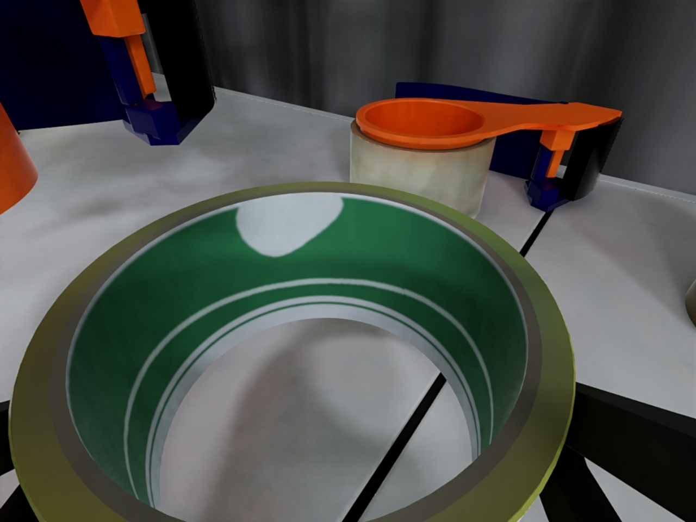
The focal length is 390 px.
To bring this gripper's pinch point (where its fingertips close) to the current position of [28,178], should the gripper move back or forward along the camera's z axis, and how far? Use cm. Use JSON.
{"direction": "forward", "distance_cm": 3.4}

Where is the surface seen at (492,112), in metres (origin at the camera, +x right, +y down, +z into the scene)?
(0.089, -0.092, 0.238)

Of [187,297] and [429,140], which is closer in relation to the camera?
[187,297]

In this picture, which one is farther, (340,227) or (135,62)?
(135,62)

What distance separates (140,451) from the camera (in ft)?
0.266

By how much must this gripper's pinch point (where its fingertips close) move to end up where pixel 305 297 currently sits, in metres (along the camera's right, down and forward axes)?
(-0.005, -0.019, 0.040)

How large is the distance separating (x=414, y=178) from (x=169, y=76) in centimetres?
12.5

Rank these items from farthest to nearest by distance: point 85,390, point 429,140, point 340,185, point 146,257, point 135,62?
point 429,140 → point 135,62 → point 340,185 → point 146,257 → point 85,390

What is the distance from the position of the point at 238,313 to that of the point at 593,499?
3.65 inches

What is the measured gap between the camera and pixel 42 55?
161 mm

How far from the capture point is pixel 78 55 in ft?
0.541

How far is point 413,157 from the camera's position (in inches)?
8.04

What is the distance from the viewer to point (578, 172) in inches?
9.65

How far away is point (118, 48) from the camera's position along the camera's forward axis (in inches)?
5.63

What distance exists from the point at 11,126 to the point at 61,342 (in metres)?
0.094

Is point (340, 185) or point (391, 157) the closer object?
point (340, 185)

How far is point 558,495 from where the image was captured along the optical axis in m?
0.067

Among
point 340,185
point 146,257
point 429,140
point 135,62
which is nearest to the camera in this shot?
point 146,257

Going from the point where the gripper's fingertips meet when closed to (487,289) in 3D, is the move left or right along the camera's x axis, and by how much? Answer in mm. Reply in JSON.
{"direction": "right", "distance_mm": 38}

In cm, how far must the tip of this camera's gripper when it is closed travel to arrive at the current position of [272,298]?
4.4

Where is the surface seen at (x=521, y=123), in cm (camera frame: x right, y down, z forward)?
(9.9, -7.9, 22.1)

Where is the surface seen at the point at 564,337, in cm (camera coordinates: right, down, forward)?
(3.5, 1.2, 6.2)

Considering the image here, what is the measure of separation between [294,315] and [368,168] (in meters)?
0.122

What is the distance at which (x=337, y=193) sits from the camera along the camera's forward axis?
101mm

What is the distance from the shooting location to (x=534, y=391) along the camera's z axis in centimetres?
5.4

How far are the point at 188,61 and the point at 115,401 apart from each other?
0.138 meters
